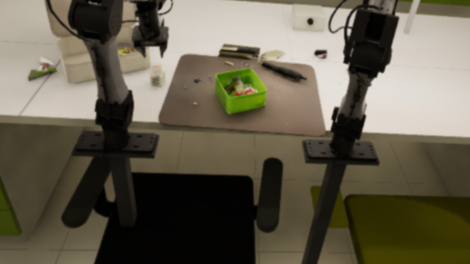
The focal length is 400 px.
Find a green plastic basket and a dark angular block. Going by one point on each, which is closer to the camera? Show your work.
Green plastic basket: at (246, 74), depth: about 136.6 cm
Dark angular block: at (248, 55), depth: about 151.8 cm
Depths: 136.6 < 151.8
Closer: green plastic basket
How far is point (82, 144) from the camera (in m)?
1.055
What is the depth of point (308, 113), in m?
1.293
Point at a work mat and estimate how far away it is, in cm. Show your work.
Position in the image: (298, 115)
Edge pixels: (168, 88), (319, 100)
Apparent size = sqrt((319 - 168)^2 + (100 - 88)^2) = 151 px
Real size: about 50.9 cm
Depth = focal length * real size / apparent size = 400 * 50.9 / 151 = 134.8 cm
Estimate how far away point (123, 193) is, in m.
1.167
